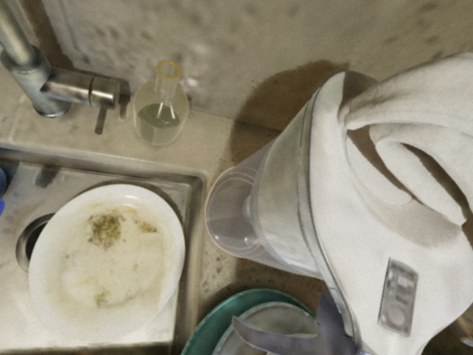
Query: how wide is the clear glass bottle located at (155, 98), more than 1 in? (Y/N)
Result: Y
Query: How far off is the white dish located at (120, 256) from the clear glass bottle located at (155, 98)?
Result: 13.0 in
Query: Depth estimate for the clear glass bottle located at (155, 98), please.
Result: 11.4 in
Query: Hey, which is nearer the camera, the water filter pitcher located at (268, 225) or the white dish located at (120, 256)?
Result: The water filter pitcher
